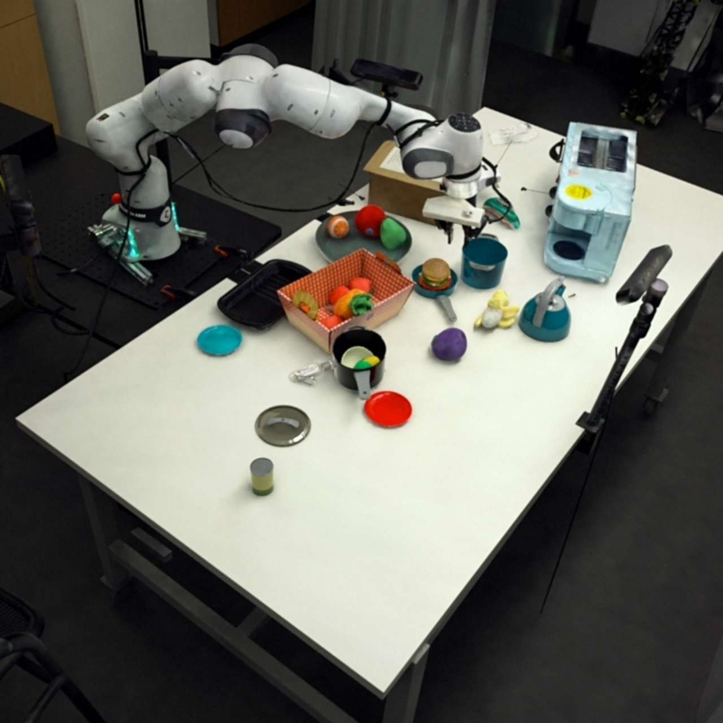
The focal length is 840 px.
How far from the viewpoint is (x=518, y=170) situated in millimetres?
2498

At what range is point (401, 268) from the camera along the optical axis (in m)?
2.113

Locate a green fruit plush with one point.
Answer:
(388, 227)

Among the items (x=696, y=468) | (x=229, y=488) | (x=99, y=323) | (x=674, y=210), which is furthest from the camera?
(x=696, y=468)

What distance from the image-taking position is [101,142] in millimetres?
1817

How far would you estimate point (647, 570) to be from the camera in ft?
7.872

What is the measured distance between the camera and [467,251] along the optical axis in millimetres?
2098

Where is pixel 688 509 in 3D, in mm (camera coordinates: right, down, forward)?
(1001, 454, 2568)

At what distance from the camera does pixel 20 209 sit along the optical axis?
1424 millimetres

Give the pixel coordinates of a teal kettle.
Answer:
[530,316]

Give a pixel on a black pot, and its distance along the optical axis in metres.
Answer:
[377,348], 1.811 metres

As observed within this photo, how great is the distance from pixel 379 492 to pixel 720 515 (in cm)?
145.4

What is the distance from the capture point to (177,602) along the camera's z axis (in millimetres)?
1949

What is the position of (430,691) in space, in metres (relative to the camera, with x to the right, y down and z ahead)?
(0.174, 0.828, 2.105)

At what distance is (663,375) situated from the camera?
2.715 meters

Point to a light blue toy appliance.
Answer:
(597,225)

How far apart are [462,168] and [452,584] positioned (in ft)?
2.881

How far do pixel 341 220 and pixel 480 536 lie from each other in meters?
0.966

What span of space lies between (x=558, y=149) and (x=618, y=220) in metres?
0.713

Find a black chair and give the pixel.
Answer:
[20,622]

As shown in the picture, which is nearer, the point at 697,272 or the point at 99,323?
the point at 99,323

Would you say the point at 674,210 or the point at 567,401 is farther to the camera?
the point at 674,210

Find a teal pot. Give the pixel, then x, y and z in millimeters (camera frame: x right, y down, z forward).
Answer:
[483, 258], at (310, -261, 2124)
